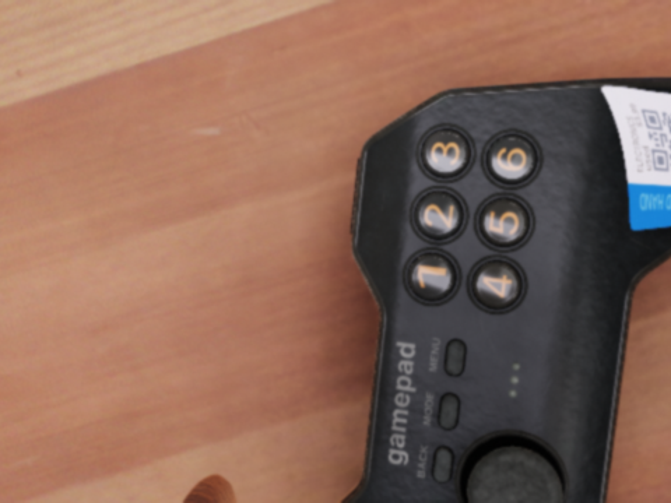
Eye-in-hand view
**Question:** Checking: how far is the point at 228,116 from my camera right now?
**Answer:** 254 millimeters.

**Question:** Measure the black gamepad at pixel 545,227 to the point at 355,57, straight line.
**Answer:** 74 millimeters.

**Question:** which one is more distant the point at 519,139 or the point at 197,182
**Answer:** The point at 197,182.

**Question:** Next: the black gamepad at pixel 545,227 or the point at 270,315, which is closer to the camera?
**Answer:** The black gamepad at pixel 545,227.

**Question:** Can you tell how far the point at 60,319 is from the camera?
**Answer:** 259 millimeters.

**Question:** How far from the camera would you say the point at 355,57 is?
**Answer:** 252 millimeters.

